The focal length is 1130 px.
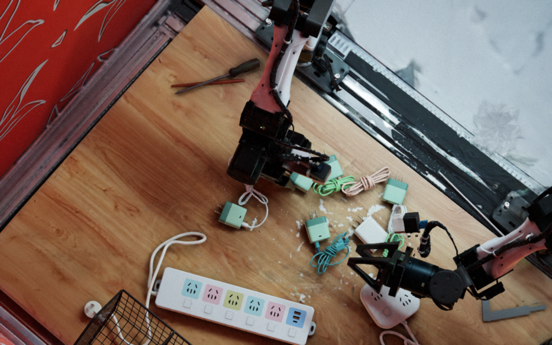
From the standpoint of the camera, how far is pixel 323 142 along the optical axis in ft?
7.50

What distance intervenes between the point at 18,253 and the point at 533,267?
3.343ft

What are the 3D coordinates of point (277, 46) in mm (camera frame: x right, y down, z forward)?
(2, -215, 1925)

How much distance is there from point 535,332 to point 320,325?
0.42 metres

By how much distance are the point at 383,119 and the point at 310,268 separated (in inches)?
13.44

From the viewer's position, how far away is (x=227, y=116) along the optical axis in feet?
7.51

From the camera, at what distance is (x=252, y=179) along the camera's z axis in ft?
6.79

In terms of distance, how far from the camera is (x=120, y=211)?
2240 millimetres

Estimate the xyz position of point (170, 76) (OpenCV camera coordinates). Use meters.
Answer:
(-0.216, -0.196, 2.305)

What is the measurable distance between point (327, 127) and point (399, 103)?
15.6cm

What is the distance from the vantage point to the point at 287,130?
6.655ft

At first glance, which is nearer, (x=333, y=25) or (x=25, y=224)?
(x=25, y=224)

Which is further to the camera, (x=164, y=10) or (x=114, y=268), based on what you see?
(x=164, y=10)

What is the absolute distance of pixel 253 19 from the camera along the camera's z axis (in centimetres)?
233.8

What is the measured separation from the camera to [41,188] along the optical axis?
7.367ft

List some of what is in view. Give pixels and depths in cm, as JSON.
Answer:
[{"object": "green plug", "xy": [315, 231], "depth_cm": 221.6}, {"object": "white plug", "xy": [374, 230], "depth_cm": 222.1}, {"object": "white power strip", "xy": [274, 318], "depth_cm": 217.4}, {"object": "black wire basket", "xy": [98, 329], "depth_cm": 191.8}]

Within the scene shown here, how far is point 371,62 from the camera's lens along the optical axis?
233.4 centimetres
